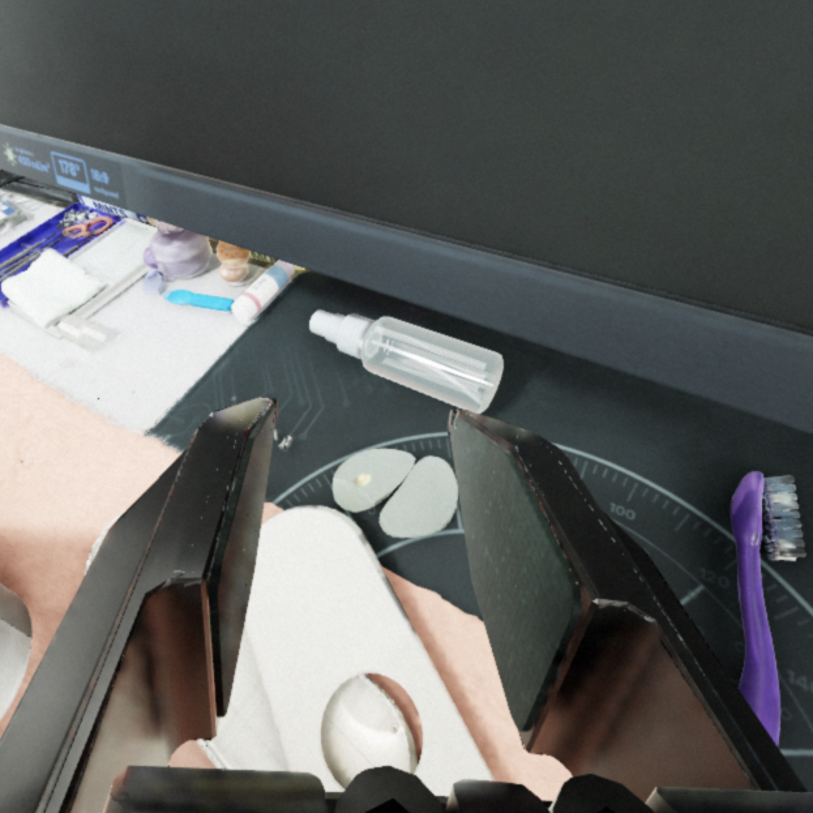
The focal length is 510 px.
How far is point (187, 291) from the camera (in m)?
0.370
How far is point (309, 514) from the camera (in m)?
0.232
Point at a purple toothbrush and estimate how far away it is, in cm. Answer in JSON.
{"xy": [761, 693], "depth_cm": 16.6}
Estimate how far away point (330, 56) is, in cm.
13.0
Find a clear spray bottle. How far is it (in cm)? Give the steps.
Pixel: (419, 368)
Edge pixels: (363, 341), (497, 386)
Span in pixels = √((497 − 363)² + (386 − 341)²) = 141 px
True span ≈ 7.3 cm
Distance from the camera = focal length × true span / span in pixels = 510 × 7.3 / 141 = 26.4 cm
